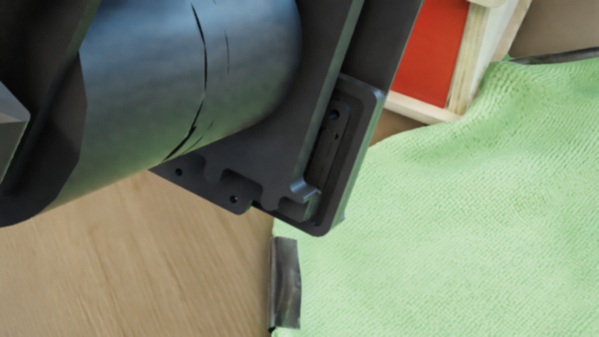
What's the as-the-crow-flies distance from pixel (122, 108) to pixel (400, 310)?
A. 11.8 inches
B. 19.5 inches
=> A
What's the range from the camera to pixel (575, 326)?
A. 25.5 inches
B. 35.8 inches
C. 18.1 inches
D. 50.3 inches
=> C
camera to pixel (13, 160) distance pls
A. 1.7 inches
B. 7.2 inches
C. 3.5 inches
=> B
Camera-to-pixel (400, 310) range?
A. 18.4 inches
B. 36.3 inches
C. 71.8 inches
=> A
